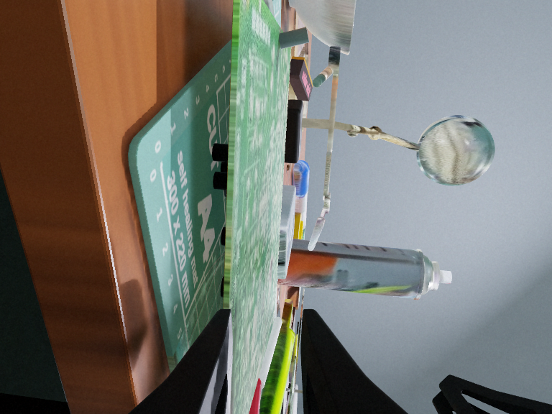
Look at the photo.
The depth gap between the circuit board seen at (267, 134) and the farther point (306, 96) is 212 mm.
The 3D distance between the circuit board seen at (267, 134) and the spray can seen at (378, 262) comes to 267 mm.
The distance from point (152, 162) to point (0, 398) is 1294 mm.
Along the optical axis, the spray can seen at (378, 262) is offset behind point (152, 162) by 306 mm.
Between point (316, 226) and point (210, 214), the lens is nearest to point (210, 214).
